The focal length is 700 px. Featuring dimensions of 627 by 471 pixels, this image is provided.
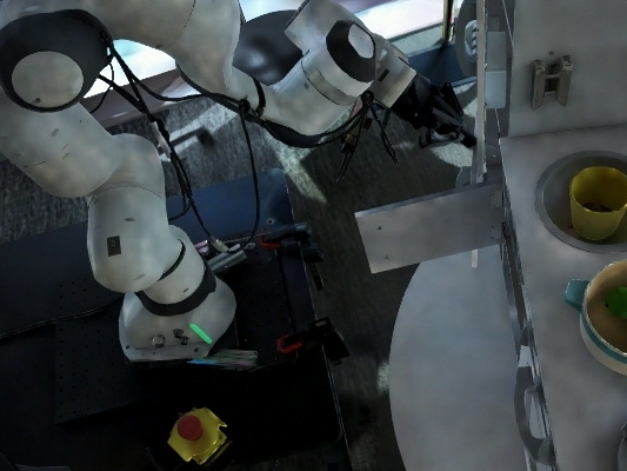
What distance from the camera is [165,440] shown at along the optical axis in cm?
121.9

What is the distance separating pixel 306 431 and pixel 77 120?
2.099 feet

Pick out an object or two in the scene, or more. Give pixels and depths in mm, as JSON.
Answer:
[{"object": "yellow cup", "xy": [613, 180], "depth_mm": 942}, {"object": "stop button", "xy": [189, 440], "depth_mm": 1152}]

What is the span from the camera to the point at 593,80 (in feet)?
3.033

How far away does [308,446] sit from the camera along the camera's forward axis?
3.845 ft

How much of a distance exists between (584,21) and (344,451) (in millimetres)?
1380

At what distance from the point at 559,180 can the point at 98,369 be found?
2.862ft

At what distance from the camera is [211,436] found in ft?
3.772

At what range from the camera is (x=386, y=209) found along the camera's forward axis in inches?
43.68

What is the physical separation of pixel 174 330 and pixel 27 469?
570 millimetres

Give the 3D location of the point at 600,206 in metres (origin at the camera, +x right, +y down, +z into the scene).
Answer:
(0.388, -0.039, 0.955)

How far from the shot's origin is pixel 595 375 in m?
0.812

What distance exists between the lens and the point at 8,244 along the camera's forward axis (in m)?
1.524

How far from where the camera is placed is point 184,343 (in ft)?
4.027

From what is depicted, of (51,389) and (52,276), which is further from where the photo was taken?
(52,276)

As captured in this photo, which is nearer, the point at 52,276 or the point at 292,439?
the point at 292,439

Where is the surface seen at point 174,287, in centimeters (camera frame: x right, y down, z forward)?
(-22.1, 8.3, 111.6)

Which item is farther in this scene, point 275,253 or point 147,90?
point 275,253
